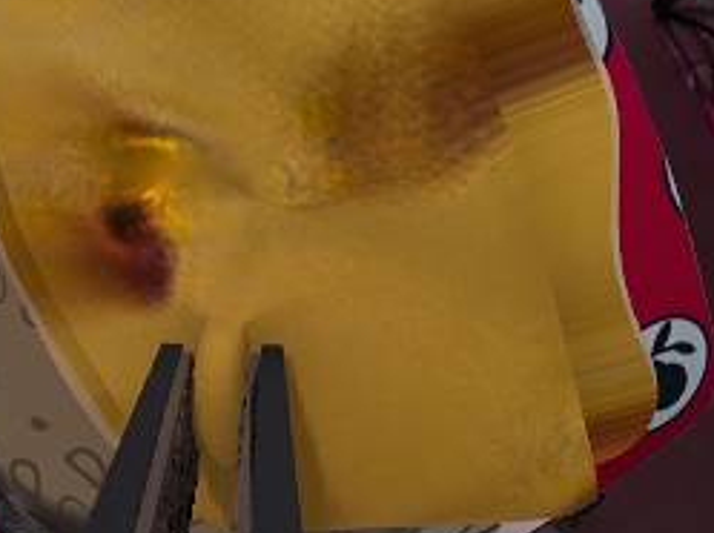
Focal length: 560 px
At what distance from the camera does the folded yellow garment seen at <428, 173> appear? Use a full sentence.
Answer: The estimated depth of the folded yellow garment seen at <428, 173> from the camera is 97 millimetres.
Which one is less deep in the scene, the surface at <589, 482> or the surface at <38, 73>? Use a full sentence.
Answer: Comparing the surface at <589, 482> and the surface at <38, 73>, the smaller distance from the camera belongs to the surface at <38, 73>.
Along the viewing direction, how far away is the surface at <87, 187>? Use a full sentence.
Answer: The surface at <87, 187> lies at roughly 106 millimetres from the camera.
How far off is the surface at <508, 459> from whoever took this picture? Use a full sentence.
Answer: The z-distance from the camera to the surface at <508, 459> is 120 millimetres.
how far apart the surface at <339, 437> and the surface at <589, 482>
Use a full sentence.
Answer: From the surface at <339, 437> to the surface at <589, 482> it is 63 millimetres.
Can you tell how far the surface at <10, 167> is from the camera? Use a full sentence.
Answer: From the lens, the surface at <10, 167> is about 109 millimetres away.
